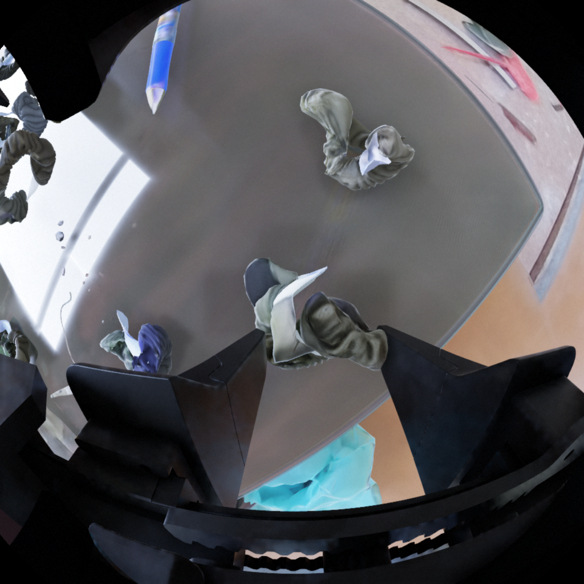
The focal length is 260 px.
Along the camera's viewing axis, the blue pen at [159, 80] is 101 mm out.
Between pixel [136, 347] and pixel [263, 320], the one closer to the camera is pixel [263, 320].
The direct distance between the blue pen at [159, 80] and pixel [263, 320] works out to 147 mm.
